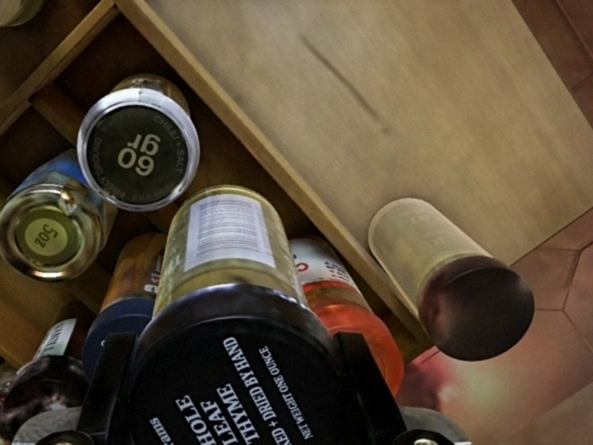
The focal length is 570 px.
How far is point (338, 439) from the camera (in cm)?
12.9
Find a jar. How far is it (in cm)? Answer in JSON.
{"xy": [472, 285], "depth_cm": 26.3}
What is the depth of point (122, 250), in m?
0.35
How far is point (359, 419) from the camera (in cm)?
11.4
